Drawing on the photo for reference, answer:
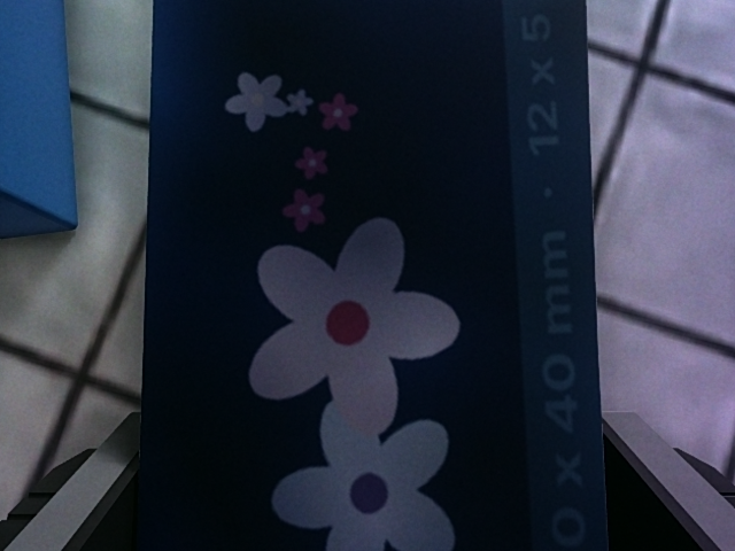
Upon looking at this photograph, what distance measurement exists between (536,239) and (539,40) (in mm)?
25

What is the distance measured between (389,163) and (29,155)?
2.46 inches

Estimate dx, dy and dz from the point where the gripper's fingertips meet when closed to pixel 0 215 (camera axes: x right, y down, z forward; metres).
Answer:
(-0.061, -0.039, 0.013)

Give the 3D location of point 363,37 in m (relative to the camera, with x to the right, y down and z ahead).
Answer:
(0.000, -0.029, 0.072)

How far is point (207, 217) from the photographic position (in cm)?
6.8

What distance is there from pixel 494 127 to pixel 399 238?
17 mm

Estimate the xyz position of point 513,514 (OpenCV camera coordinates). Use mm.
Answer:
(16, 25, 62)

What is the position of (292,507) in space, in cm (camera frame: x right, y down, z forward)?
(-0.8, 2.5, 6.4)

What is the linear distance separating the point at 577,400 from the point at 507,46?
42 mm

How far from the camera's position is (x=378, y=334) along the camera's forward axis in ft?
0.22

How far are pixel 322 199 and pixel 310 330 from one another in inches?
0.60

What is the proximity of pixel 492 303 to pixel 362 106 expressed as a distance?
0.03 meters

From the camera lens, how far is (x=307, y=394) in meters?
0.07

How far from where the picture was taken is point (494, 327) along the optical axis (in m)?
0.07

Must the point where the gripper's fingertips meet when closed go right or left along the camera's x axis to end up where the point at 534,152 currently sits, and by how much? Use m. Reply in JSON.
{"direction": "right", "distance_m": 0.017}

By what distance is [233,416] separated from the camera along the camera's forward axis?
6.5cm

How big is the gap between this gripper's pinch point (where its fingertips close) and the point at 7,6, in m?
0.09

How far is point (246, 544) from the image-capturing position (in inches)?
2.48

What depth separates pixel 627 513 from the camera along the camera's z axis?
0.07 m

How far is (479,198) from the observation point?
0.07 meters

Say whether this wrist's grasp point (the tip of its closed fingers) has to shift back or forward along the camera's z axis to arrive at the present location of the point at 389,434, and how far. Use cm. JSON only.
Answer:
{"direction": "back", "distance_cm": 1.7}

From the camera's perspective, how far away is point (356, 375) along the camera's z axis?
0.215 ft
